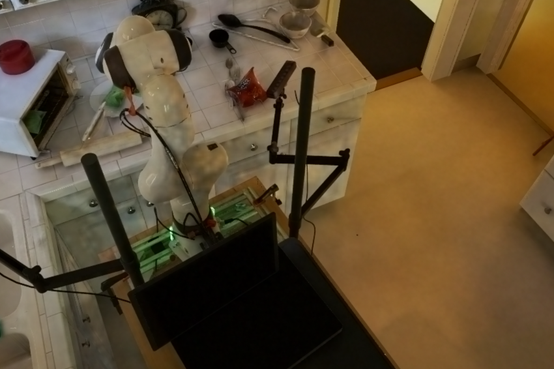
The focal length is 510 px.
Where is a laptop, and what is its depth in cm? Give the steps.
Pixel: (261, 295)
Edges: (177, 354), (304, 278)
Size in the image = √((304 - 177)² + (354 - 278)²) = 148 px
Real size ≈ 37.1 cm
Depth = focal length · real size / size in the image = 510 · 37.1 / 148 = 127.8 cm
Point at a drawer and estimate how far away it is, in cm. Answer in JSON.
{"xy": [546, 192], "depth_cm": 243.8}
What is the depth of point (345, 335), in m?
1.306
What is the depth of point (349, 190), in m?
2.822
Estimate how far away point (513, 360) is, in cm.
224.5
